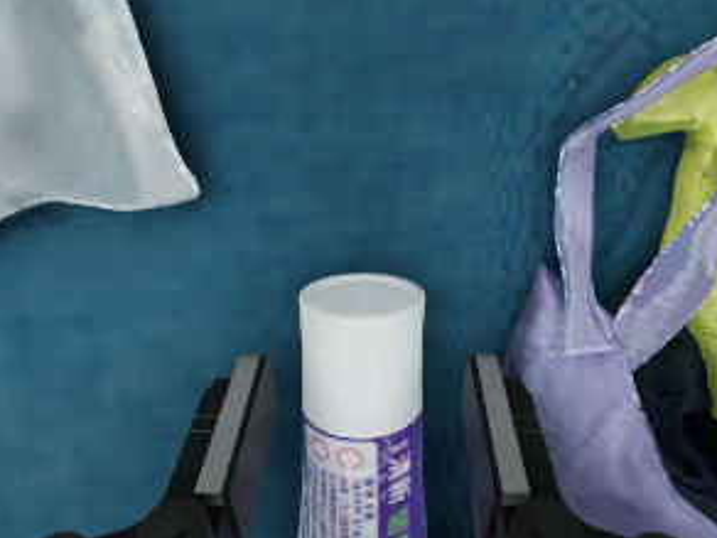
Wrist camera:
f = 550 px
- What's the distance to the spot at [101, 305] from the camera position (mm)?
- I'd say 165 mm.
- What's the depth to the spot at [693, 18] (mm)?
- It's 136 mm away.
- How far away from the viewer does the purple toothpaste tube at [376, 499] sit (mm)?
- It's 142 mm away.
